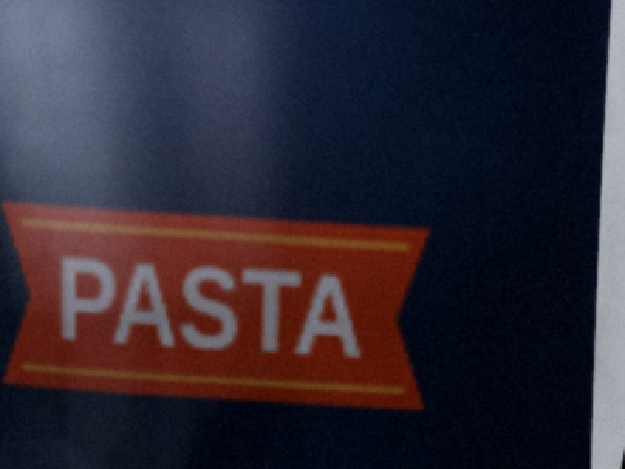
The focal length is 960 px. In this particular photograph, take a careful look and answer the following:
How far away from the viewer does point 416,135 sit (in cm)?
9.1

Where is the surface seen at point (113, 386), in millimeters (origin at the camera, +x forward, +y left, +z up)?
(88, 19, -14)

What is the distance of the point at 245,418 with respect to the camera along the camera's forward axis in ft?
0.291

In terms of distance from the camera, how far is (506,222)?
92 millimetres

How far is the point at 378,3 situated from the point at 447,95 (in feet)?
0.035

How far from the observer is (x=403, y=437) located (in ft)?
0.297

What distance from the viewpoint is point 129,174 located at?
8.8 centimetres

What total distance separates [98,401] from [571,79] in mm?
54

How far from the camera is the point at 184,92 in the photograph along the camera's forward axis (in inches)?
3.50

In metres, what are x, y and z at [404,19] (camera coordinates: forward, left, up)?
(0.091, -0.008, 0.020)

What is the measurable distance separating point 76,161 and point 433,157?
33mm

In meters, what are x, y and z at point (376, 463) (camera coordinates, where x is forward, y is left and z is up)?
(0.090, -0.006, -0.022)

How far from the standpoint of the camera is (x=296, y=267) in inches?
3.52

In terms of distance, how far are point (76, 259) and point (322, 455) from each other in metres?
0.030

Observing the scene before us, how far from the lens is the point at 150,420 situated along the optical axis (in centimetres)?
8.8

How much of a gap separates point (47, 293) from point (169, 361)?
0.013 metres

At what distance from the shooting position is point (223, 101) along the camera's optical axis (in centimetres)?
8.9
